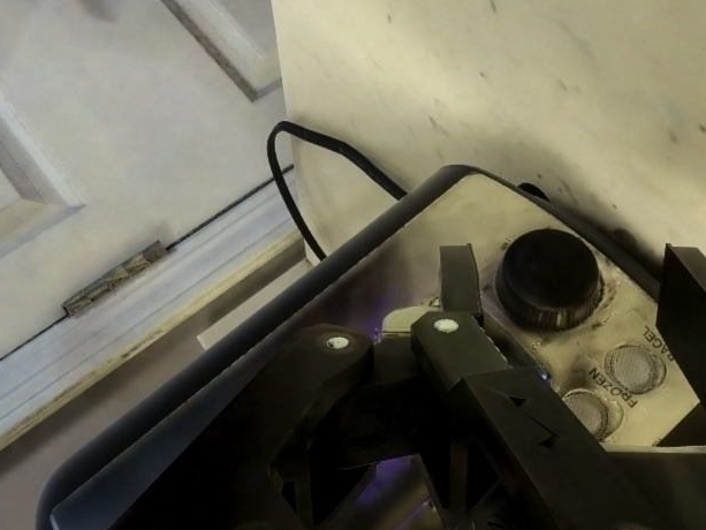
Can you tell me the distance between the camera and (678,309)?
153mm

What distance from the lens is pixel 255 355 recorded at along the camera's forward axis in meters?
0.22

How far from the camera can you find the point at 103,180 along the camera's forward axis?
2.225 feet

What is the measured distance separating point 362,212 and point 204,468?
0.35m

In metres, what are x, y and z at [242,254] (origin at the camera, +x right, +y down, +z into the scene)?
(-0.094, -0.011, 0.634)

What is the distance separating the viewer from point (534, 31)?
0.20 metres

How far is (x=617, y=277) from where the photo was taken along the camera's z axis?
20.6cm

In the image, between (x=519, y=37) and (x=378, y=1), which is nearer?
(x=519, y=37)

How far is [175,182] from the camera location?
2.230 feet

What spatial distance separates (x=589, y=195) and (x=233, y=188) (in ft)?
1.60

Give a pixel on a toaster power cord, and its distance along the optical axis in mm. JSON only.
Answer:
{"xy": [297, 130], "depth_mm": 412}

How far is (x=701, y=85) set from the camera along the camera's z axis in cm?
16.7

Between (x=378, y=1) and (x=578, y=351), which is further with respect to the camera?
(x=378, y=1)

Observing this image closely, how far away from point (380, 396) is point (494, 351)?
0.02 metres

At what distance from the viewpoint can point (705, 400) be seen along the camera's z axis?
13.9cm

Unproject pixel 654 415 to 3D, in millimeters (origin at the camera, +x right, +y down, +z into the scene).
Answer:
(81, 40, 193)

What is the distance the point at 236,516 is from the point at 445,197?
16.6 cm
